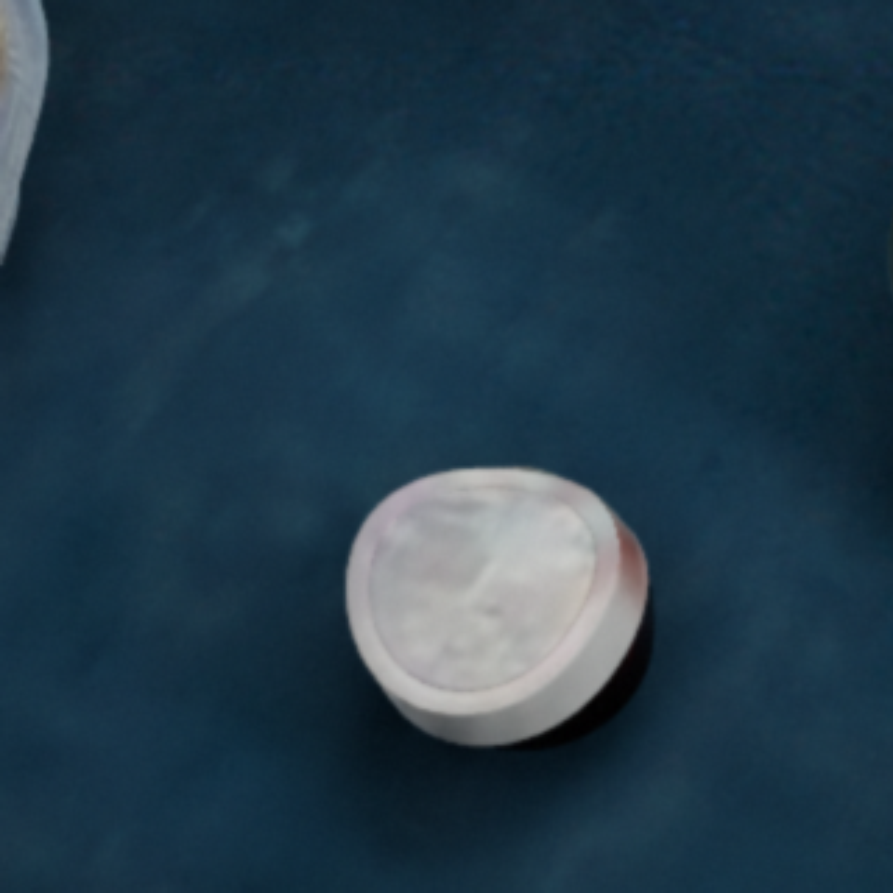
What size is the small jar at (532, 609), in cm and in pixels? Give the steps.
Actual span ~ 4.0 cm
Opposite edges: (346, 609), (652, 609)
Span in pixels = 652 - 346 = 306 px
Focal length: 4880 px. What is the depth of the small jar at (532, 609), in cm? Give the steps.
Depth = focal length * actual span / span in pixels = 4880 * 4.0 / 306 = 63.8 cm
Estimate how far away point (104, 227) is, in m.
0.72
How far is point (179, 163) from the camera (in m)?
0.72
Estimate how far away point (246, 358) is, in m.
0.70
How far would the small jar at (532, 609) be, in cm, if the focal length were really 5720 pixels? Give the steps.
Depth = focal length * actual span / span in pixels = 5720 * 4.0 / 306 = 74.8 cm
